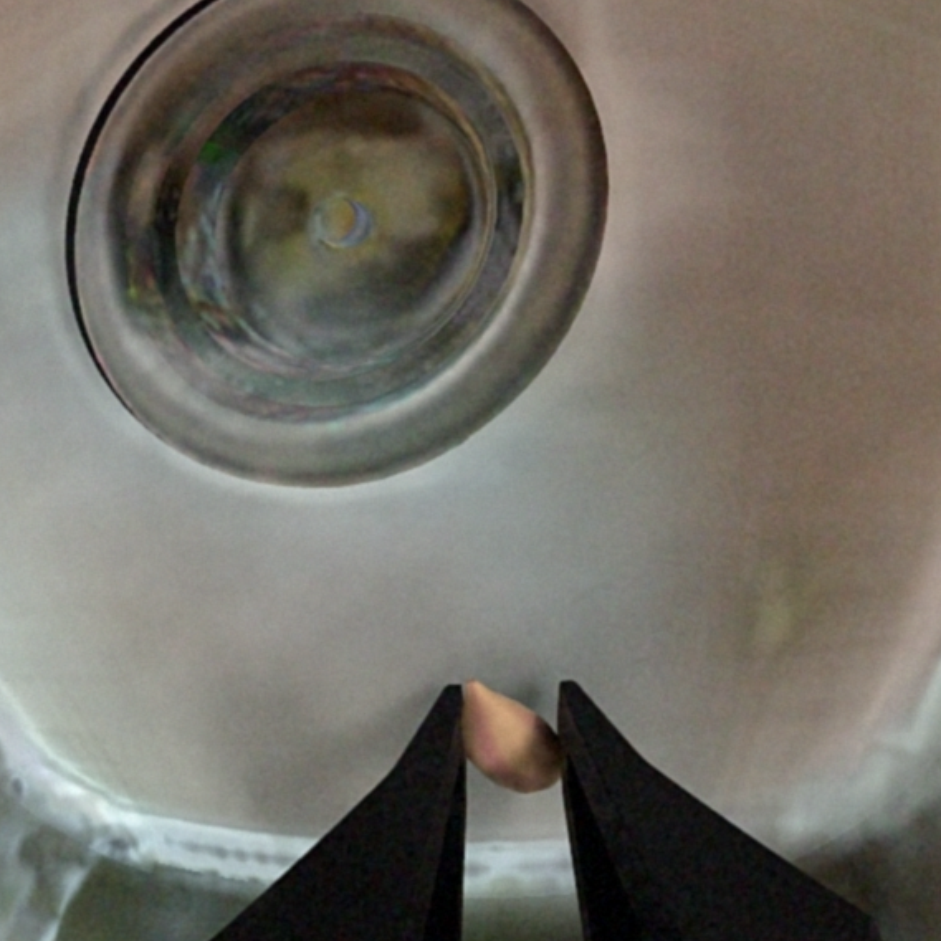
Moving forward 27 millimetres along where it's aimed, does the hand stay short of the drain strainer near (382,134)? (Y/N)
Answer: Y.
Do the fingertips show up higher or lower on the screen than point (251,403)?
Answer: Lower.
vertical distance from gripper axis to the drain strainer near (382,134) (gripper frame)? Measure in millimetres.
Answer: Up 118 millimetres.
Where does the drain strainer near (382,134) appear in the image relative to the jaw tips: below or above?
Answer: Above.
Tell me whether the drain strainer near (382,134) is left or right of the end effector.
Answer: Left.
